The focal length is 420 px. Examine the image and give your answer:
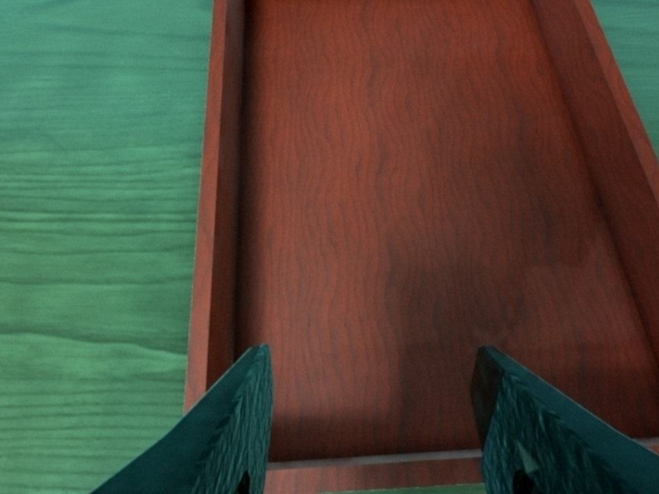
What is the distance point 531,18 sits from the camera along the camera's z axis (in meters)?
0.265

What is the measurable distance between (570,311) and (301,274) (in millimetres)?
128

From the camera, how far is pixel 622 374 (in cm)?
18.1

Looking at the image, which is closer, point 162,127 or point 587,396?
point 587,396

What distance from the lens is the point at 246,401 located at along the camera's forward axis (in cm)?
6.8

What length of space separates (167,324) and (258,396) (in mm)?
149

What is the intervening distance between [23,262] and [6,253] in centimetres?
1.3

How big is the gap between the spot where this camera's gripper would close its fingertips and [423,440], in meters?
0.106

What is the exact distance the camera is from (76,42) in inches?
11.56

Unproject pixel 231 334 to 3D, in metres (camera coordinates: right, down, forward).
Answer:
(-0.046, 0.041, 0.197)

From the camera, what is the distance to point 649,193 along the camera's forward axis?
0.178 m

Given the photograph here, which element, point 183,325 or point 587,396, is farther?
point 183,325

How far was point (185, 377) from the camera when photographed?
20.0cm

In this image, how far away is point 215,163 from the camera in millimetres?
198

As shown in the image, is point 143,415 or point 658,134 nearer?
point 143,415

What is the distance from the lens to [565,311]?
0.193 meters

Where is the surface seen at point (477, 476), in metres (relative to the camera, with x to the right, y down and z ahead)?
(0.050, 0.077, 0.141)

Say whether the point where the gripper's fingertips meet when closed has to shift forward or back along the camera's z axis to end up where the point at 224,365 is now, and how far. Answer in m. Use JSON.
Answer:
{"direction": "forward", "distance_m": 0.090}

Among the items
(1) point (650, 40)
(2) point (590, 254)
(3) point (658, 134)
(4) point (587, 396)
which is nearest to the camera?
(4) point (587, 396)

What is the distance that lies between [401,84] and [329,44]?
0.056 metres

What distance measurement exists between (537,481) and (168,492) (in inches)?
2.08

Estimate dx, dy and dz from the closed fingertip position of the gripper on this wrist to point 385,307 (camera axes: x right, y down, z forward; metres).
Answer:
(0.018, 0.002, 0.109)

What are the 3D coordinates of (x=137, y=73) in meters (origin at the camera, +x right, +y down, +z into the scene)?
(-0.126, -0.115, 0.278)

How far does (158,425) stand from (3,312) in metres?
0.106

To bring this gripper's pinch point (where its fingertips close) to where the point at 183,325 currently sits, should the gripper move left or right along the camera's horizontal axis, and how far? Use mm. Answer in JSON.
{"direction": "left", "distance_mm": 82}

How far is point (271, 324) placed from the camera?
0.202 meters

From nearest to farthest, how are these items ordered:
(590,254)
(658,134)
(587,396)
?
(587,396) → (590,254) → (658,134)
